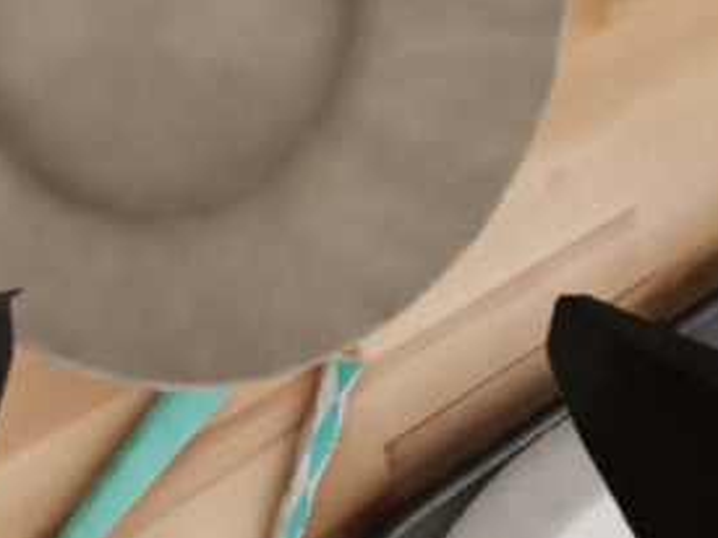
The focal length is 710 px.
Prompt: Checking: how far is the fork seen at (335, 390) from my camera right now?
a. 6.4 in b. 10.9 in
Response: b

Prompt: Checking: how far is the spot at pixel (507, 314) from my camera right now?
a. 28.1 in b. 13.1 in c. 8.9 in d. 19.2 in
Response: b

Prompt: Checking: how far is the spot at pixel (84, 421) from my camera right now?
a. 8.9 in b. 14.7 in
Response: a

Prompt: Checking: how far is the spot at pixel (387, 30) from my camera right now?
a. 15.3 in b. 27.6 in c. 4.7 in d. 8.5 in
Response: d

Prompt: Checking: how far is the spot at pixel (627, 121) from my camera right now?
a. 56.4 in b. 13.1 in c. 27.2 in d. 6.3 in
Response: b

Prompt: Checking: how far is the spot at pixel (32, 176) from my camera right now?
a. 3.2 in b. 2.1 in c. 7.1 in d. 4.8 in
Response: c

